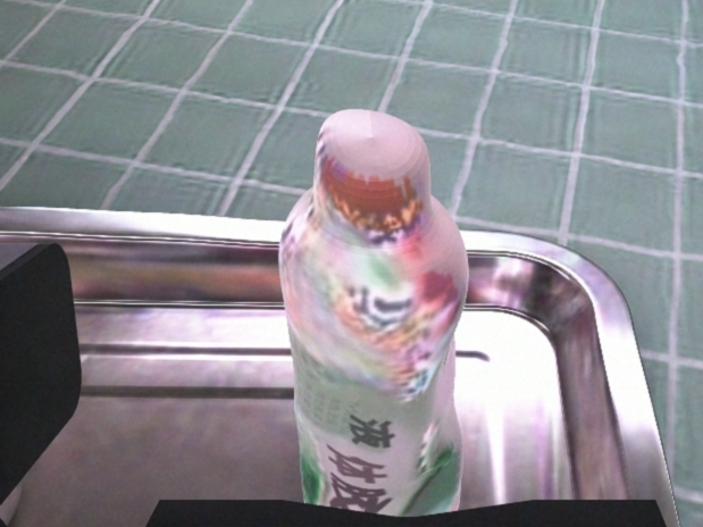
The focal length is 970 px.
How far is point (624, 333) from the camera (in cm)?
27.5
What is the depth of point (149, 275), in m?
0.293
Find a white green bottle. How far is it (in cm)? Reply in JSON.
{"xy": [390, 459], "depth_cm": 20.0}
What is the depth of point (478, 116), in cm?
38.2
